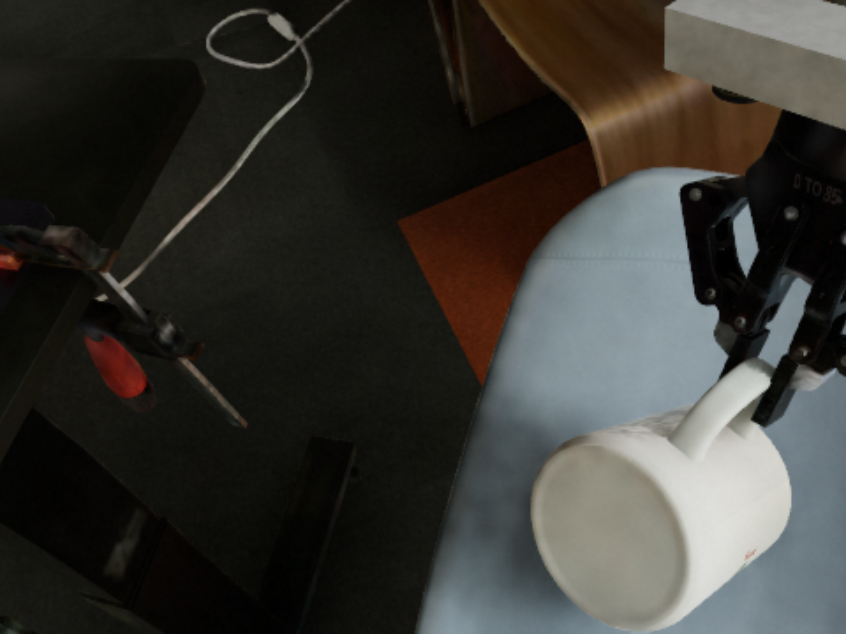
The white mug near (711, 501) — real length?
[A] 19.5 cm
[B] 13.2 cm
[B]

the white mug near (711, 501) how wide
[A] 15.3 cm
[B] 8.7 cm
[B]

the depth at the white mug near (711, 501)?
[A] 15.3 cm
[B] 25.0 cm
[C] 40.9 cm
[C]

